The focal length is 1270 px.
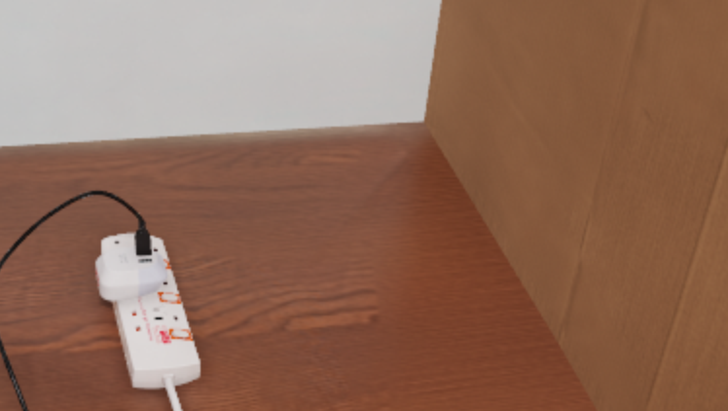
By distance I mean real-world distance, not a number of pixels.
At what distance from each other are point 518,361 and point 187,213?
1.305ft

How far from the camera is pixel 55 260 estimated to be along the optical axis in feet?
4.333

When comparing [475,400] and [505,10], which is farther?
[505,10]

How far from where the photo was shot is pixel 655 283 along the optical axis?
1116 millimetres

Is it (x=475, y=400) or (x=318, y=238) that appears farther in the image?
(x=318, y=238)

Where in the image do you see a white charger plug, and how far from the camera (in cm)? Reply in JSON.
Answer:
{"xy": [115, 273], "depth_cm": 122.6}

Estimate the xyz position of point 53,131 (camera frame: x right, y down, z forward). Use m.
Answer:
(-0.370, -0.088, 1.486)

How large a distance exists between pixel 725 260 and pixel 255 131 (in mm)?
702

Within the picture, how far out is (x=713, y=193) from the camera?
101.6cm

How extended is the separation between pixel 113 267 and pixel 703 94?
56.8 cm

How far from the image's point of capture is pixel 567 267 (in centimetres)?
128.1

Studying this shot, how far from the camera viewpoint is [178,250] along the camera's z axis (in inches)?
53.57

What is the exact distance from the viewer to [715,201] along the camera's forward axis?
1.015m

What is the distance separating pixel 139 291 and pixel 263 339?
0.435 feet

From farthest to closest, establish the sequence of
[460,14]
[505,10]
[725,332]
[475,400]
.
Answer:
[460,14] > [505,10] > [475,400] > [725,332]

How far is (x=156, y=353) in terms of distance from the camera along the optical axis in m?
1.189

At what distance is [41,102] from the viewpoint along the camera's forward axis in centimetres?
145.9

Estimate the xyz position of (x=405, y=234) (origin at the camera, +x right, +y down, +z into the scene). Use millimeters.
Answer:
(46, 32, 1435)
